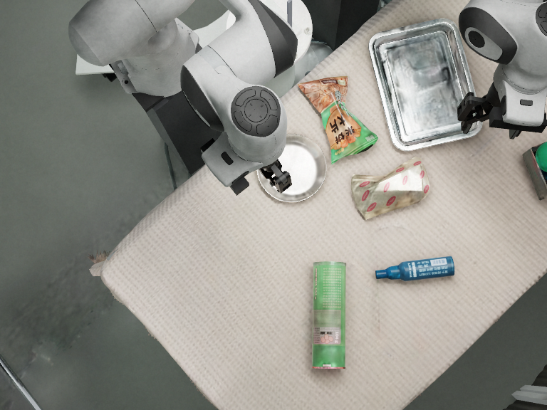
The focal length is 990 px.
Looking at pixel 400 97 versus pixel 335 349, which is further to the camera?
pixel 400 97

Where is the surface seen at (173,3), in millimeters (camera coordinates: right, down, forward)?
(-168, -339, 1659)

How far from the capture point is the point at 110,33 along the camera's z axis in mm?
1636

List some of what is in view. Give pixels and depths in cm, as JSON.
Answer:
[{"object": "green chip can", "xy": [326, 342], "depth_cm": 187.7}, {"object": "snack bag", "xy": [358, 139], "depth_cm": 196.3}, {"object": "wrapped snack", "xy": [368, 196], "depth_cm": 195.5}, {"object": "silver tray", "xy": [419, 56], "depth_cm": 202.0}, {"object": "blue bottle", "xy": [436, 263], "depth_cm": 192.1}]

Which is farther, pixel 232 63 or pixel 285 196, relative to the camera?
pixel 285 196

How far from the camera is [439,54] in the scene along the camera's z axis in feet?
6.63

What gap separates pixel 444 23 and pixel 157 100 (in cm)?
60.3

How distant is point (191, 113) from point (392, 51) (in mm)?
479

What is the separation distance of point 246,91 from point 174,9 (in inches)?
15.21

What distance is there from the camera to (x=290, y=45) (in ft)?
4.63

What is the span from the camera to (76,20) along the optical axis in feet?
5.40

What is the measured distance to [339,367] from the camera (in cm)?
187.5

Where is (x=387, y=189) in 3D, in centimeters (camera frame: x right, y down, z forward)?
(22.5, -3.0, 194.7)

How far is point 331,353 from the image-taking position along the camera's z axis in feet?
6.15

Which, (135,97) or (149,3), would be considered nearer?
(149,3)

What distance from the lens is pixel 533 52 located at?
60.26 inches

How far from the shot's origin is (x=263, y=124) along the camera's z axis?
1350 mm

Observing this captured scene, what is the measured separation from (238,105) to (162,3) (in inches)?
15.10
